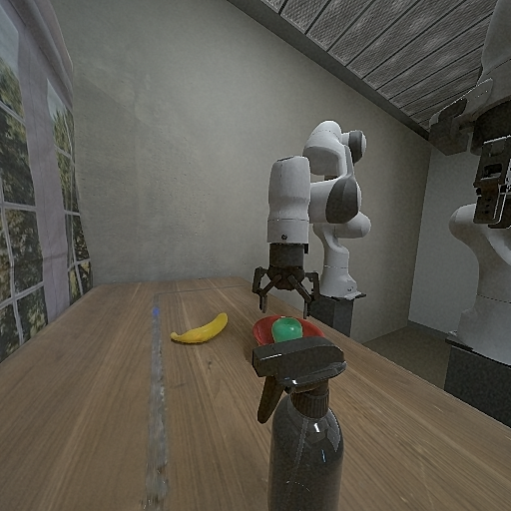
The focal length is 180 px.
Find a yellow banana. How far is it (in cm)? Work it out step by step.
Position in the image: (219, 324)
Edge pixels: (177, 341), (227, 321)
Apparent span = sqrt((227 - 177)**2 + (341 - 321)**2) = 54 px
True span ~ 13.5 cm
Distance from the camera = focal length * true span / apparent span = 180 * 13.5 / 54 = 45.0 cm
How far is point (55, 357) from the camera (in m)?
0.360
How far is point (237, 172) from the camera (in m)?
1.104
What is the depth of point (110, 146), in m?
0.813
